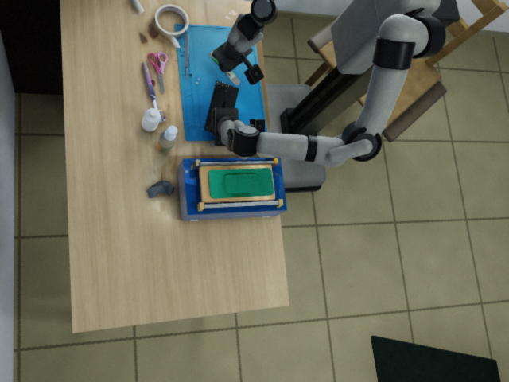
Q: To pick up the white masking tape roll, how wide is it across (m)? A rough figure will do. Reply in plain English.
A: The white masking tape roll has a width of 0.1m.
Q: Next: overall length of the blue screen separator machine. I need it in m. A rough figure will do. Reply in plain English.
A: Along its longest axis, the blue screen separator machine measures 0.3m.
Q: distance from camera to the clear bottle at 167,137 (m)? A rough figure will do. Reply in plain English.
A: The camera is separated from the clear bottle at 167,137 by 1.4m.
